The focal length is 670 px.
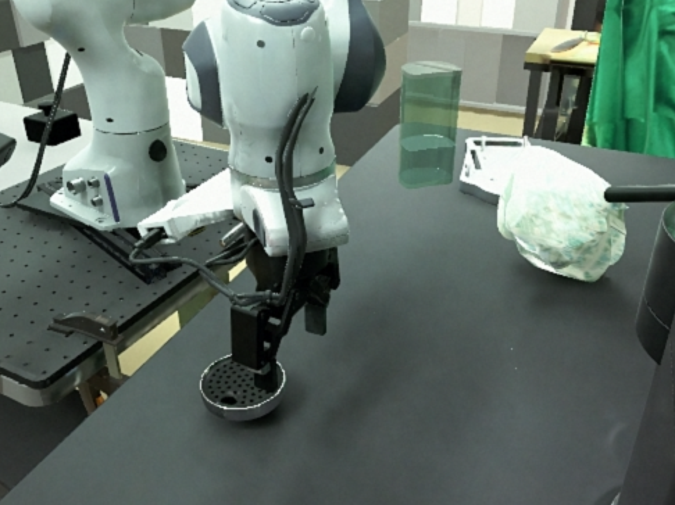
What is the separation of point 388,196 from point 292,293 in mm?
608

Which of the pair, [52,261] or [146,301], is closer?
[146,301]

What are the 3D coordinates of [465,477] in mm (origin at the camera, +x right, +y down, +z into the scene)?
(123, 215, 649)

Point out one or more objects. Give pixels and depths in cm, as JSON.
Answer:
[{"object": "round perforated disc", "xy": [206, 386], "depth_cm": 71.0}]

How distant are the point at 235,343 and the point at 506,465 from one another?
29.5 centimetres

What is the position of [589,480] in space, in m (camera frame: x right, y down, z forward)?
(0.240, 0.217, 0.644)

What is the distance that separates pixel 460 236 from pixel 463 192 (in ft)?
0.53

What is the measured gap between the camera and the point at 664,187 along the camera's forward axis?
748mm

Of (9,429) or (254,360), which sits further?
(9,429)

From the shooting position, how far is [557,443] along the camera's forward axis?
685 mm

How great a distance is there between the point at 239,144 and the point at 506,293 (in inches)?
20.46

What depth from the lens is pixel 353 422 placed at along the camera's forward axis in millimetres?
712

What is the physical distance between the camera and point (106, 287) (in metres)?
0.92

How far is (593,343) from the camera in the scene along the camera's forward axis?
0.82m

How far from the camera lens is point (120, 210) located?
992 mm

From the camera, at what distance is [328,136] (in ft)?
1.76

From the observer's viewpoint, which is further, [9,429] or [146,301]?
[9,429]

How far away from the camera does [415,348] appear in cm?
81.5
